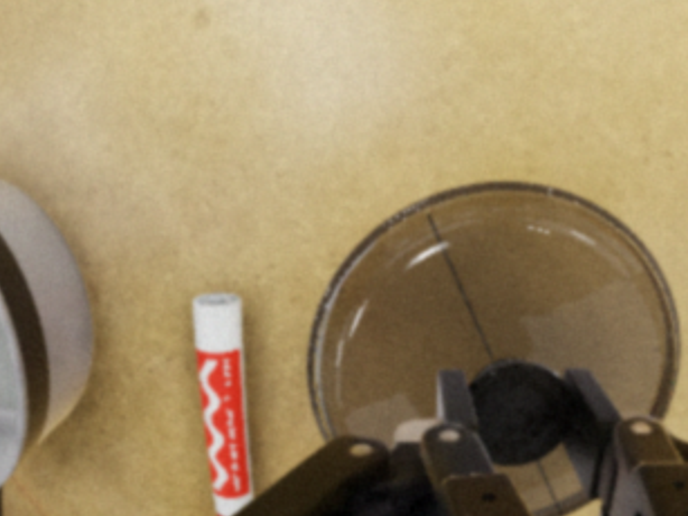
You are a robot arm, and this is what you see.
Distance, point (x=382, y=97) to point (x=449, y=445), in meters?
Approx. 0.130 m

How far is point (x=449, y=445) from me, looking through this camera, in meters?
Approx. 0.113 m

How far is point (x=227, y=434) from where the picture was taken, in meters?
Approx. 0.217 m

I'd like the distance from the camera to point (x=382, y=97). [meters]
Approx. 0.203 m

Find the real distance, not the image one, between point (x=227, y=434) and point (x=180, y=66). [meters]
Approx. 0.138 m

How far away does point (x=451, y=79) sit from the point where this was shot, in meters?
Approx. 0.199 m

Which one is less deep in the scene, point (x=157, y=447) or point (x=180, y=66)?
Point (x=180, y=66)

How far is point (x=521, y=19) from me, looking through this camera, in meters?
Approx. 0.191 m

